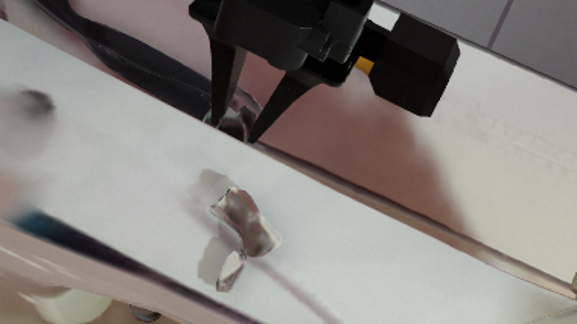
1. At what distance from the camera does the black strip at pixel (140,60) appear? Answer in a sentence.
In this image, the depth of the black strip at pixel (140,60) is roughly 779 mm.
2. Tell me the distance from the viewpoint to the spot at (344,219). Answer in a sentence.
From the viewpoint of this photo, the spot at (344,219) is 552 mm away.
3. The spot at (425,61) and the spot at (104,224): which is further from the camera? Answer in a sentence.
Of the spot at (425,61) and the spot at (104,224), the one sitting further away is the spot at (425,61).
4. Looking at this photo, what's the depth of the spot at (420,228)? Answer in a sentence.
Seen from the camera, the spot at (420,228) lies at a depth of 774 mm.
5. Next, the distance between the black strip at pixel (140,60) and the spot at (338,14). Answer in a sentence.
The black strip at pixel (140,60) and the spot at (338,14) sit about 195 mm from each other.
6. Could you estimate how far the spot at (23,110) is from the camera? Answer in a sentence.
As far as I can tell, the spot at (23,110) is 555 mm from the camera.
7. i need the depth for the spot at (218,177)
Answer in a sentence.
The spot at (218,177) lies at roughly 554 mm from the camera.
8. Range to the spot at (338,14)? Answer in a sentence.
The spot at (338,14) is at a depth of 620 mm.
